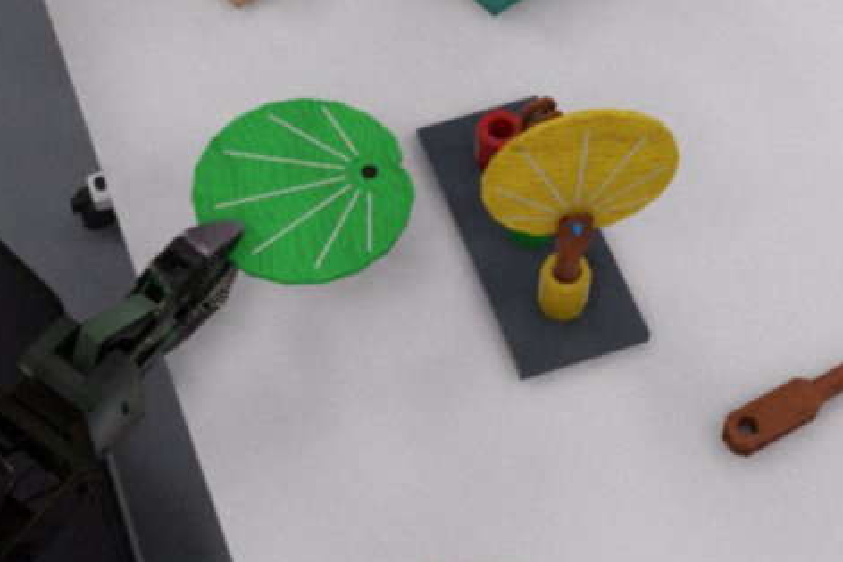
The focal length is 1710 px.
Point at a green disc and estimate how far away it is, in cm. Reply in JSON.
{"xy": [300, 157], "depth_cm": 115.5}
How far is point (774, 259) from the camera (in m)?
1.227
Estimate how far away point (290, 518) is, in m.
1.128
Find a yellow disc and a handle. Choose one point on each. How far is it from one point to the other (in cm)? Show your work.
Yellow disc: at (581, 172), depth ≈ 106.1 cm
Handle: at (788, 402), depth ≈ 115.2 cm
Offset across the image ≈ 20.8 cm
Depth offset = 115.2 - 106.1 = 9.1 cm
Distance = sqrt(offset across the image^2 + depth offset^2) = sqrt(20.8^2 + 9.1^2) = 22.7 cm
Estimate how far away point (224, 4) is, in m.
1.342
